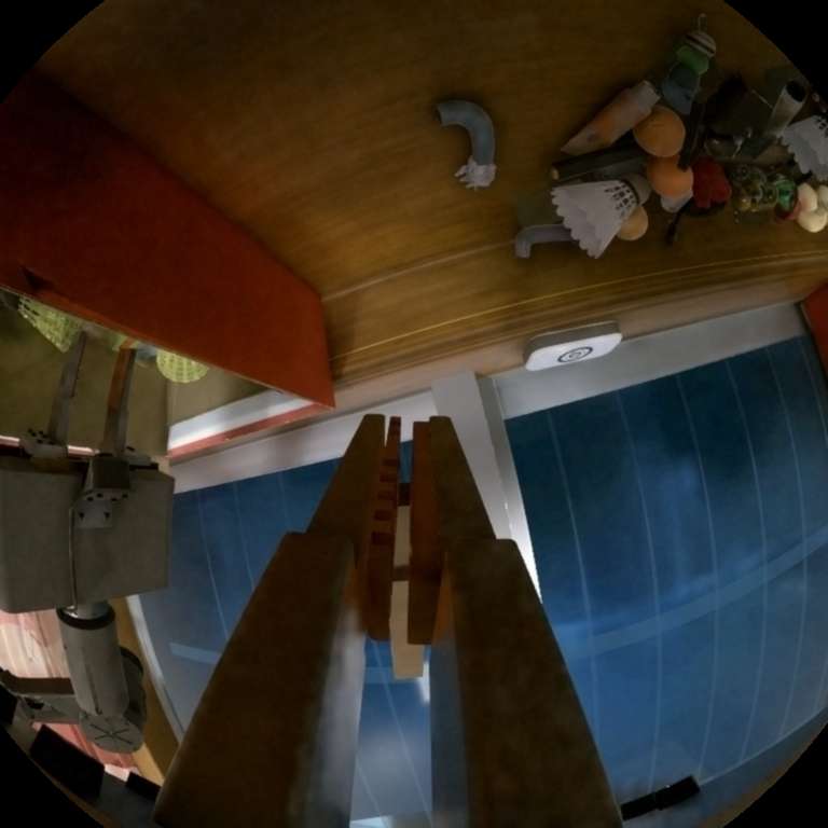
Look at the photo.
sideways move needed to align with the toy @ (745, 191)?
A: 29.0 cm to the left
B: 29.0 cm to the right
Answer: B
From the wrist camera, does the white shuttlecock @ (594, 220) show up left or right of the gripper?
A: left
B: right
Answer: B
Gripper-to-orange ball @ (662, 137) alignment offset, please.
A: 15.8 cm to the right, 14.3 cm up
B: 15.8 cm to the left, 14.3 cm up
C: 15.8 cm to the right, 14.3 cm down
D: 15.8 cm to the left, 14.3 cm down
Answer: A
What depth does the camera see the white shuttlecock @ (594, 220) at?
A: 10.3 cm
B: 19.8 cm
Answer: B
